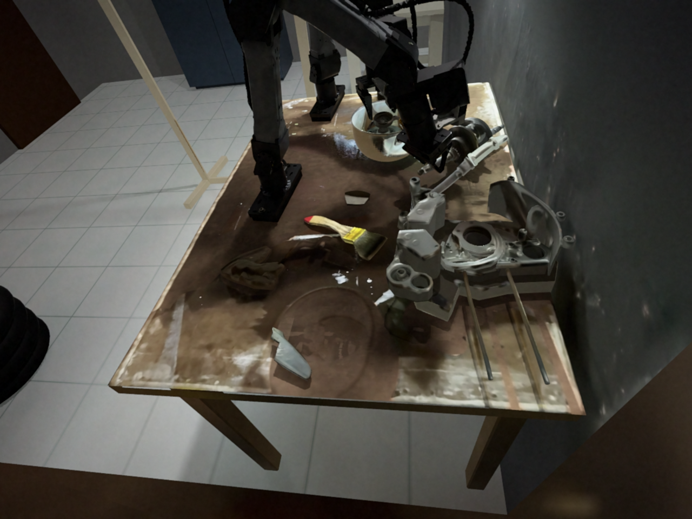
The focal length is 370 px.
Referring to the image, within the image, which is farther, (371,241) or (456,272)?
(371,241)

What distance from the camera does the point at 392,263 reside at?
61.8cm

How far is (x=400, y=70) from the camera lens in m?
0.61

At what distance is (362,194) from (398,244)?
0.26 metres

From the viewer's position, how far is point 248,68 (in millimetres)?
667

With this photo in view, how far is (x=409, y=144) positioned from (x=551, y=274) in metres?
0.36

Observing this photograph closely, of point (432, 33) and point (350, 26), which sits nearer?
point (350, 26)

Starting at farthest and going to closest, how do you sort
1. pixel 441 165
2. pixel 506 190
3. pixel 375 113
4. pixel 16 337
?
pixel 16 337
pixel 375 113
pixel 441 165
pixel 506 190

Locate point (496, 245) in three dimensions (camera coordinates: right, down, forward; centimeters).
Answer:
(25.8, -2.5, 63.7)

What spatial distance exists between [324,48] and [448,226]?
2.179 feet

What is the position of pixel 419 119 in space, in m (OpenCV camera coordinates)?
(0.135, -0.256, 0.681)

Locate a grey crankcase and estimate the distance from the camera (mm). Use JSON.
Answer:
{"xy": [453, 263], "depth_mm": 622}

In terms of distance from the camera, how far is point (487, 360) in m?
0.51

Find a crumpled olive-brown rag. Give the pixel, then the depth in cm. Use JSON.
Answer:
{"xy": [238, 270], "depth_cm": 73.2}

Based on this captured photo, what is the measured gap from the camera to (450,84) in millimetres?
627

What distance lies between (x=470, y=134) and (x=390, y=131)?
0.23 metres

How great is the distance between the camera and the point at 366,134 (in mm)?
898

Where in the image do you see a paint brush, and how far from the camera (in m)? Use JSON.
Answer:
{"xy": [363, 244], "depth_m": 0.741}

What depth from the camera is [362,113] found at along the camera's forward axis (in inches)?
39.07

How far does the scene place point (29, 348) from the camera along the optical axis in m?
1.51
